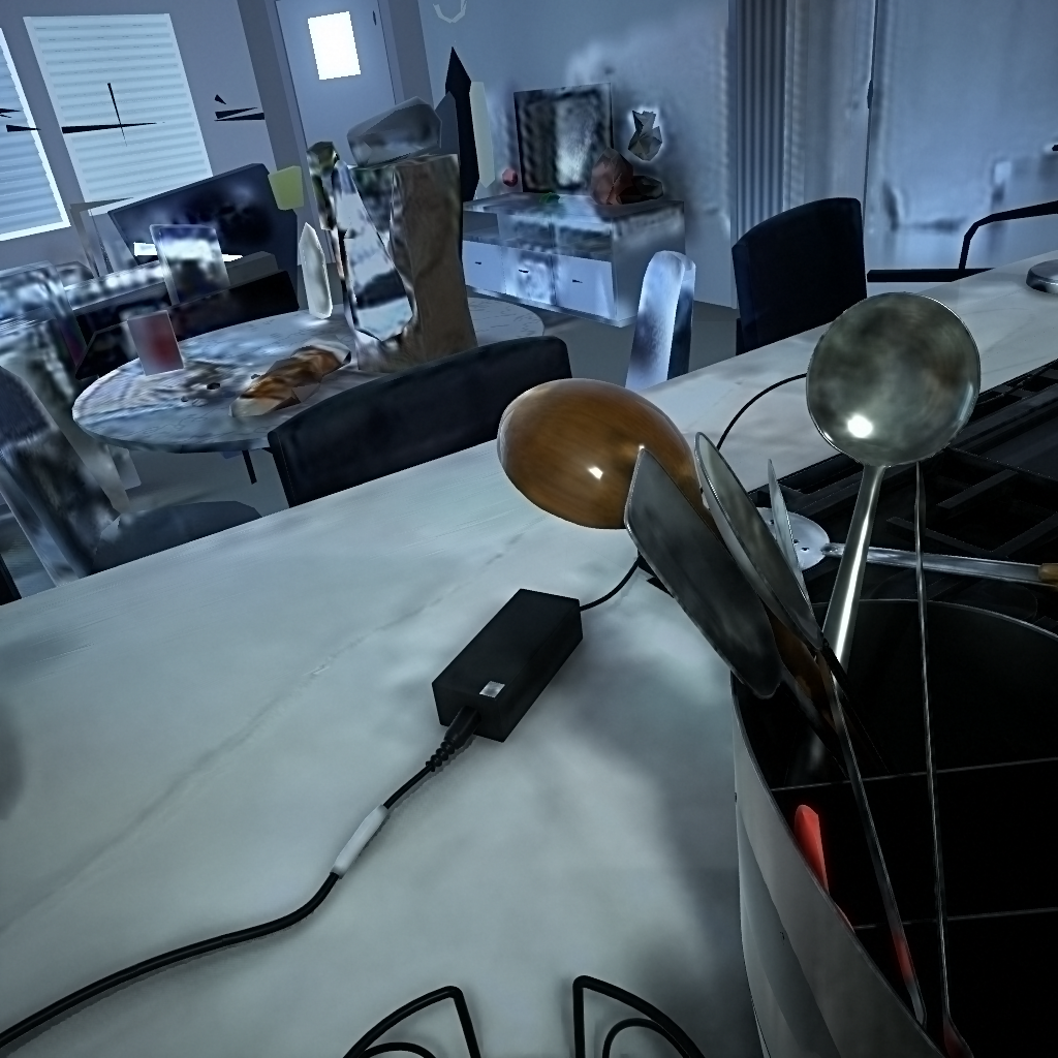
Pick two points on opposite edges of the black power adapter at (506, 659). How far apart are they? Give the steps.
Physical size ≈ 5.4 cm
Opposite edges: (475, 635), (544, 688)
Apparent size = √((544 − 475)² + (688 − 635)²) = 87 px
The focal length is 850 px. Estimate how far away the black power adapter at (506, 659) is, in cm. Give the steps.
Depth = focal length × physical size ÷ apparent size = 850 × 5.4 ÷ 87 = 52.8 cm
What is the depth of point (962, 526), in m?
0.680
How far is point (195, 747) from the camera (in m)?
0.521
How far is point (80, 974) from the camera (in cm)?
38.9
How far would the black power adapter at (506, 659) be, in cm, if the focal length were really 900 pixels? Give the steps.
Depth = focal length × physical size ÷ apparent size = 900 × 5.4 ÷ 87 = 55.9 cm
